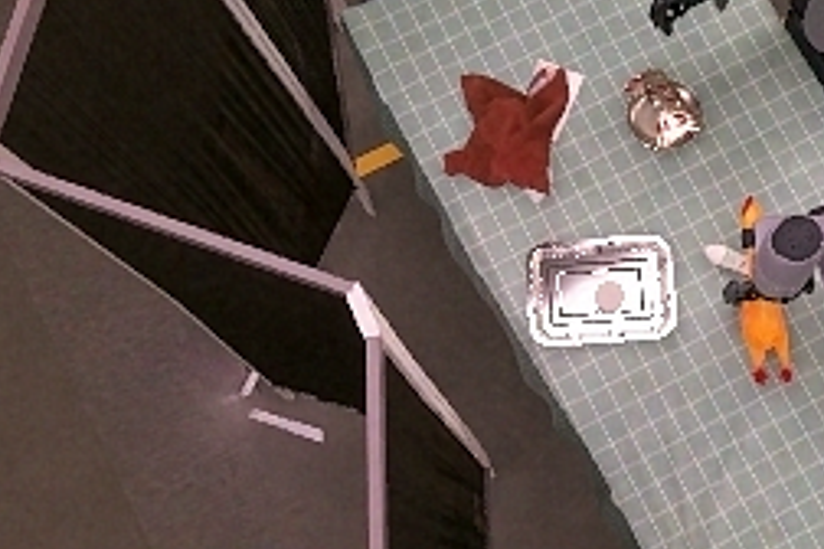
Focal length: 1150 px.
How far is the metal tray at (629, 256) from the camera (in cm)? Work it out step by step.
Real span ≈ 25.6 cm
Edge pixels: (527, 296), (673, 284)
Span in the image = √((673 - 527)² + (296 - 284)²) = 146 px
Distance from the camera = focal length × real span / span in the image = 1150 × 25.6 / 146 = 201.6 cm
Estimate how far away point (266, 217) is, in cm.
221.1
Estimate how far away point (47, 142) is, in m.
1.410
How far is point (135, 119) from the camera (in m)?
1.625
